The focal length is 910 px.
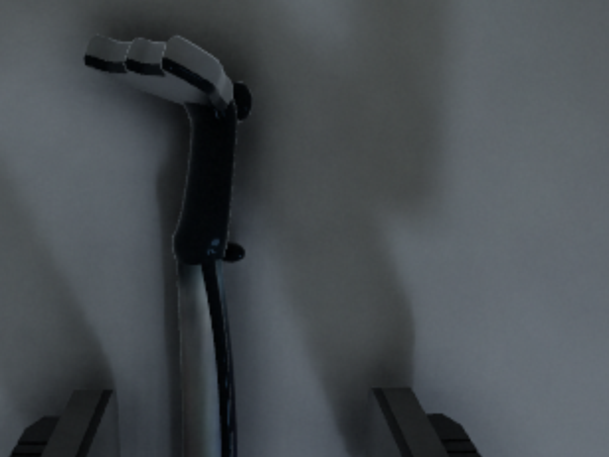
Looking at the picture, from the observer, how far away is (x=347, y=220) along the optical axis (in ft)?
0.51

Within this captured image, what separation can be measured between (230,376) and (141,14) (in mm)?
60

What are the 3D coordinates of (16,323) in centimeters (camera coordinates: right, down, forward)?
(-5.0, 1.6, 15.3)

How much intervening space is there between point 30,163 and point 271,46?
0.04 metres

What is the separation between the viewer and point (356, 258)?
0.15 meters

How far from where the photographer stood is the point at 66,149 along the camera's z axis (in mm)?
147

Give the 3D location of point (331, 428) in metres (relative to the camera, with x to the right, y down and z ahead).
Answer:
(0.005, 0.036, 0.162)

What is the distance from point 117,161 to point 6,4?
0.03m

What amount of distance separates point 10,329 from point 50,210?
0.073ft

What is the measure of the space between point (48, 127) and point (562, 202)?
0.09 m

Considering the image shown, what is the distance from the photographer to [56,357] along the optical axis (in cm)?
15.4

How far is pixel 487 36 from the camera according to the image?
5.89 inches

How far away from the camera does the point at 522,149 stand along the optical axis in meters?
0.15

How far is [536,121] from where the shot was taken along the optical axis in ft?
0.50

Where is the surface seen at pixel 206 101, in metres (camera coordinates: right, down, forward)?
(-0.015, -0.019, 0.135)

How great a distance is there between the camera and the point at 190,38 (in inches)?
5.73

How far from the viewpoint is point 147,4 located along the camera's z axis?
0.472 ft
